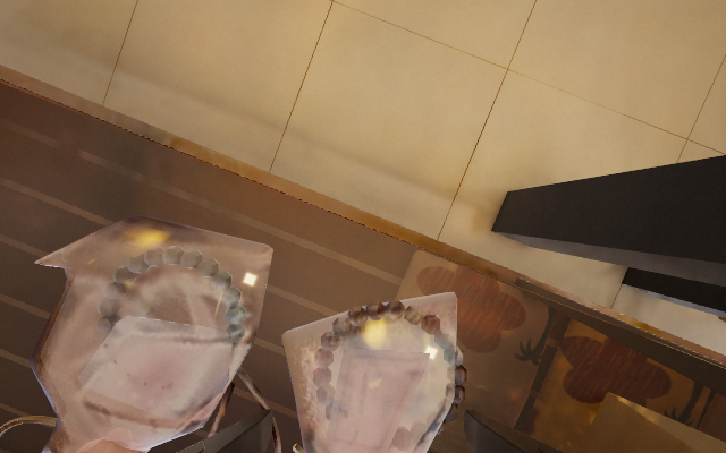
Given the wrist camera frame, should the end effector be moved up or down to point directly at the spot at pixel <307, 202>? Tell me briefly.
Up from the camera's view.

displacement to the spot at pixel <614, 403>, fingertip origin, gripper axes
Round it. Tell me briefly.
12 cm to the right, 0 cm up and 1 cm forward in the gripper frame.

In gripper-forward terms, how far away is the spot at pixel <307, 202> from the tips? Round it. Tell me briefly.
I'd say 32 cm.

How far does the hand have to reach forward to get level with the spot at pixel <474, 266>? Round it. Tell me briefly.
Close to 32 cm.

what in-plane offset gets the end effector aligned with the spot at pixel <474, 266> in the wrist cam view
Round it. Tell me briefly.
The move is 17 cm to the right and 1 cm up.

